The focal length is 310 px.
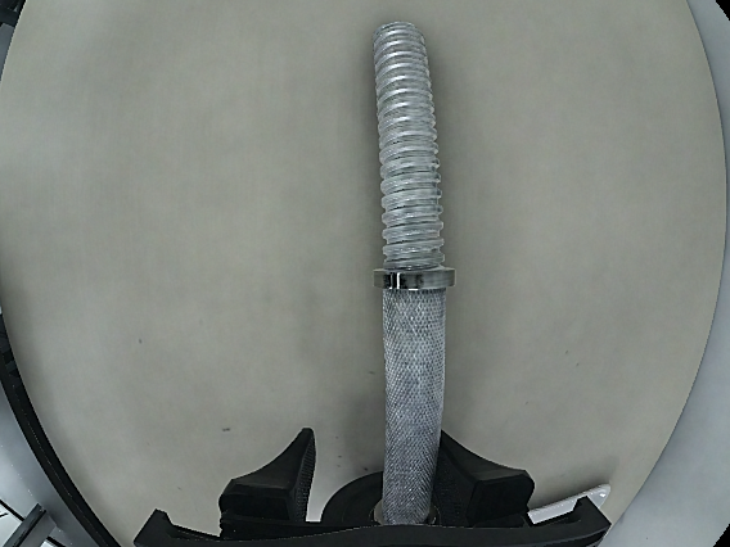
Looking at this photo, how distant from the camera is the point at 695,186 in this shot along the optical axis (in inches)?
6.13

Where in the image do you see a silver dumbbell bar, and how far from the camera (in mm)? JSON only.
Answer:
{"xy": [420, 260], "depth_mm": 111}

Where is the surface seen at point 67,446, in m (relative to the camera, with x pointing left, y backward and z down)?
(0.279, -0.165, 0.166)

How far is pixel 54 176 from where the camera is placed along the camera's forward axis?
4.88 inches

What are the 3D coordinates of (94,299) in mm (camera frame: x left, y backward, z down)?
(168, -143, 17)

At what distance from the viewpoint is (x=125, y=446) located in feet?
0.54

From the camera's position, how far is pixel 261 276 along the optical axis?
14.8 cm

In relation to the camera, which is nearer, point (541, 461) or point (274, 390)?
point (274, 390)

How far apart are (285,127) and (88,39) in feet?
0.57

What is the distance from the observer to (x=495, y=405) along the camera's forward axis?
0.569 ft

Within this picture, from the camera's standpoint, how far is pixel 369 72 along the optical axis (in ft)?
0.43

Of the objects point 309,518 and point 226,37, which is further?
point 309,518

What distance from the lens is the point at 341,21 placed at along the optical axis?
0.12 m

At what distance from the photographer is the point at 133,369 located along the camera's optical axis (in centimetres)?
15.3

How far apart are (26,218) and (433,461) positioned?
30.1 cm

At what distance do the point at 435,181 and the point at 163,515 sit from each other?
0.535 ft

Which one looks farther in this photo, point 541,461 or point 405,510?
point 541,461

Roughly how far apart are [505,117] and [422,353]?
12.6 cm
